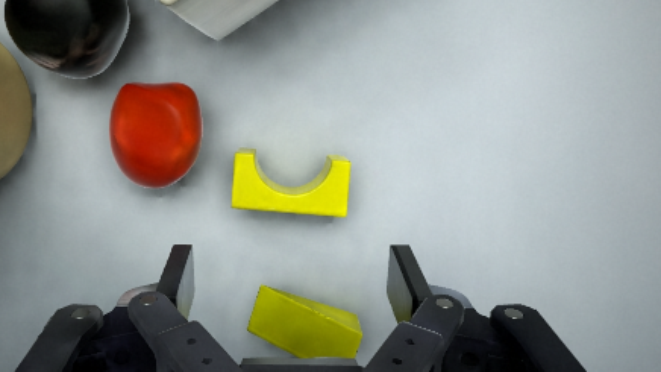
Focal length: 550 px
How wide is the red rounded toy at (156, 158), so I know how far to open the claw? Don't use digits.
five centimetres
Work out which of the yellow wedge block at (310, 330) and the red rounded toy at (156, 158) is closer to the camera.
the red rounded toy
